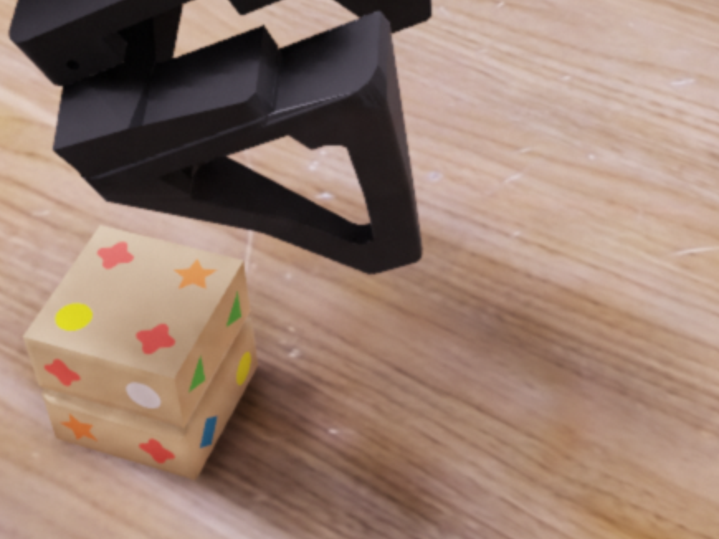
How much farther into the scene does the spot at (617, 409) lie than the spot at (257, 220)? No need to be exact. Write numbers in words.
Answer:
twelve centimetres
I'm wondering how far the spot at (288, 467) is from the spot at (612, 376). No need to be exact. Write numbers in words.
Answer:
ten centimetres
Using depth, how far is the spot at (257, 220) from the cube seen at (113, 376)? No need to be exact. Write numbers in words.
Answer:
ten centimetres
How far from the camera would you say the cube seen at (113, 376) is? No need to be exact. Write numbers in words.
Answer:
thirty-eight centimetres
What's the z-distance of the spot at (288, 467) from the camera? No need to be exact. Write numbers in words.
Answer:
forty-one centimetres
